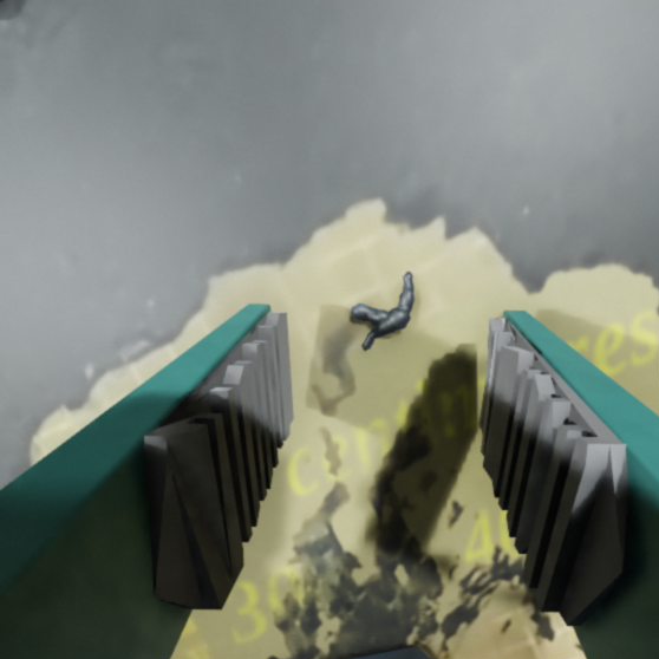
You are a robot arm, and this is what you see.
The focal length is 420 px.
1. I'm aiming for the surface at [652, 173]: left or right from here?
Right, that's it.
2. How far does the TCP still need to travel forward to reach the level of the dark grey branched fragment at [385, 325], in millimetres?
12 mm forward.
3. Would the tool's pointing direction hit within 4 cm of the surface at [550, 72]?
No.
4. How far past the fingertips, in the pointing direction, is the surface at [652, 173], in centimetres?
2.3 cm forward.
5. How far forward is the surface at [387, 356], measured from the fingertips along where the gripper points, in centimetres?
Roughly 1.4 cm.
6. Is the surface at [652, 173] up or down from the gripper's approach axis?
It's up in the gripper's frame.
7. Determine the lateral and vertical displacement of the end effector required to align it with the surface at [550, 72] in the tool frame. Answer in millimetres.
Shift 33 mm right and 53 mm up.
